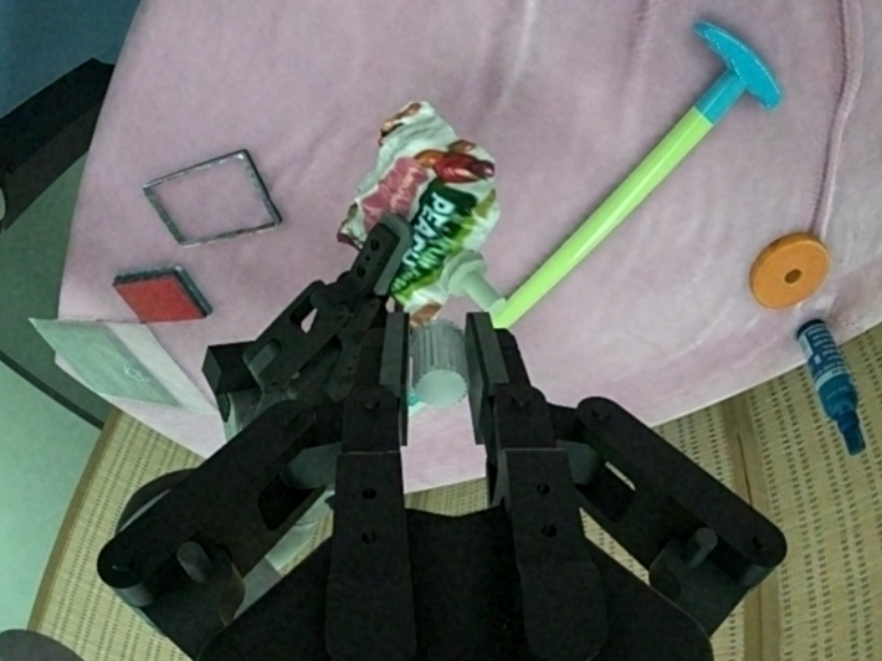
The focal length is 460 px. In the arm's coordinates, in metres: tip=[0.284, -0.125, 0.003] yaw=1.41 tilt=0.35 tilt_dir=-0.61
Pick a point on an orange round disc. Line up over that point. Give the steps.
Orange round disc: pixel (790, 292)
Going straight down, the gripper lands at: (464, 177)
Gap right in the picture ≈ 0.315 m
Gap up in the picture ≈ -0.122 m
Picture right, in the arm's axes = (cos(yaw), sin(yaw)) = (cos(1.41), sin(1.41)) = (0.160, 0.987)
Picture up, in the arm's axes = (-sin(yaw), cos(yaw)) = (-0.987, 0.160)
Move = gap right · picture right + gap up · picture up = 0.315 · (0.160, 0.987) + (-0.122) · (-0.987, 0.160) = (0.171, 0.291) m
Goal = tip + move = (0.284, -0.125) + (0.171, 0.291) = (0.455, 0.166) m
Length of the move = √(0.171² + 0.291²) = 0.338 m
Lined up already (within 0.02 m)? 0.338 ≥ 0.02, so no
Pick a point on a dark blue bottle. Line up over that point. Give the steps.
Dark blue bottle: pixel (842, 398)
Going straight down, the gripper lands at: (464, 177)
Gap right in the picture ≈ 0.383 m
Gap up in the picture ≈ -0.166 m
Picture right, in the arm's axes = (cos(yaw), sin(yaw)) = (cos(1.41), sin(1.41)) = (0.160, 0.987)
Picture up, in the arm's axes = (-sin(yaw), cos(yaw)) = (-0.987, 0.160)
Move = gap right · picture right + gap up · picture up = 0.383 · (0.160, 0.987) + (-0.166) · (-0.987, 0.160) = (0.225, 0.351) m
Goal = tip + move = (0.284, -0.125) + (0.225, 0.351) = (0.509, 0.226) m
Length of the move = √(0.225² + 0.351²) = 0.417 m
Lined up already (within 0.02 m)? 0.417 ≥ 0.02, so no
